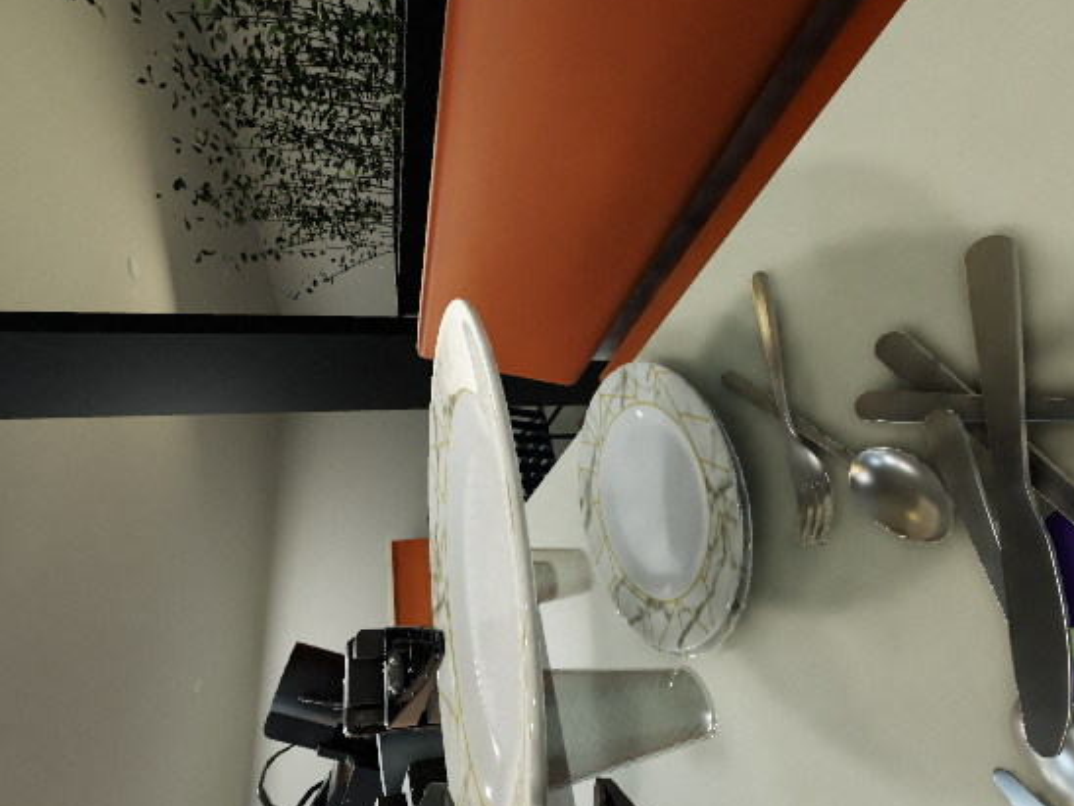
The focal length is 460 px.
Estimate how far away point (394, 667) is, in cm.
34.2
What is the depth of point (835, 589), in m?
0.271
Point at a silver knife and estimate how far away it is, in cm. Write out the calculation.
Position in the image: (1016, 508)
Opposite edges: (990, 235), (1055, 756)
Apparent size = √((1055 − 990)² + (756 − 235)²) = 525 px
Actual size ≈ 20.4 cm
Depth = focal length × actual size / apparent size = 460 × 20.4 / 525 = 17.9 cm
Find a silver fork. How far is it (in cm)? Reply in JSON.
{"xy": [800, 461], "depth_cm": 28.7}
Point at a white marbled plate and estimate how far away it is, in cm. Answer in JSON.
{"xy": [479, 777], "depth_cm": 20.6}
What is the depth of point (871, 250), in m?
0.246
